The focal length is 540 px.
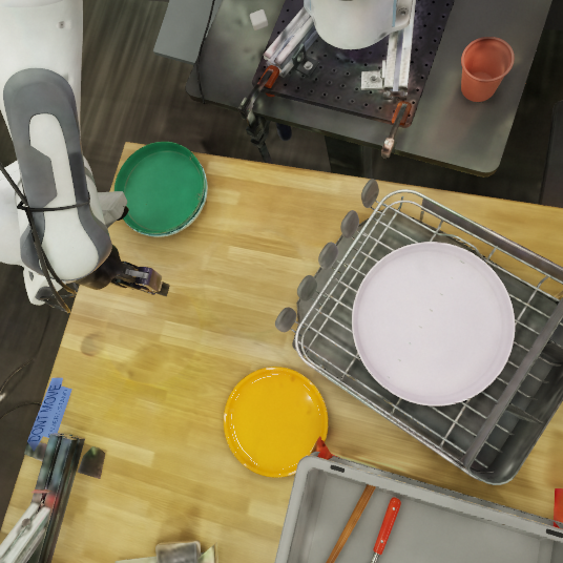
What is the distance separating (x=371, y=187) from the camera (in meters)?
0.843

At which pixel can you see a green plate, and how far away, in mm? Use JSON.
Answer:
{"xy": [169, 185], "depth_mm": 1032}

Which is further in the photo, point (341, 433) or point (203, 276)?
point (203, 276)

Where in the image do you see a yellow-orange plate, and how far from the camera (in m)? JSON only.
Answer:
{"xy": [270, 442], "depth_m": 0.910}

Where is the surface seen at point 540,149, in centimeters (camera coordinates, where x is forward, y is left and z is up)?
(167.7, -79.4, 40.5)

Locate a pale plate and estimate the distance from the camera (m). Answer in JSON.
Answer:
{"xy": [461, 337], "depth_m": 0.833}

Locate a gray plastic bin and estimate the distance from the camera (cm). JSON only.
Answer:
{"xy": [534, 557], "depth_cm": 81.1}

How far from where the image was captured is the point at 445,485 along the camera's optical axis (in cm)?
85.5

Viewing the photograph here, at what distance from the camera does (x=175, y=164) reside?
3.406 ft

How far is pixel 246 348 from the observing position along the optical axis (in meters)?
0.956

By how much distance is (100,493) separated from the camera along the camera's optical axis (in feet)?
3.092

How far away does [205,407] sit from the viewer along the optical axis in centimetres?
94.5

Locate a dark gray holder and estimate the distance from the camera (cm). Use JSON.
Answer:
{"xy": [514, 409], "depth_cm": 74.9}

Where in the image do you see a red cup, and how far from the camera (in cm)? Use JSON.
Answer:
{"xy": [483, 59], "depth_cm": 91.1}

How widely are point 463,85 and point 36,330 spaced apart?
5.092 ft

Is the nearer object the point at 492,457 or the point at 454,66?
the point at 492,457

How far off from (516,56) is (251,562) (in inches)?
37.75

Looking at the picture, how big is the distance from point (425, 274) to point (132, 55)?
5.423 feet

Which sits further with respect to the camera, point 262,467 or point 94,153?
point 94,153

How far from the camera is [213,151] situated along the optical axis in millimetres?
1868

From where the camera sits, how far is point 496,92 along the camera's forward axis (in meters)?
0.931

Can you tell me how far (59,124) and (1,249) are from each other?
0.778ft

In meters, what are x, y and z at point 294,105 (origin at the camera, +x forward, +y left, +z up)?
(0.992, -0.024, 0.325)
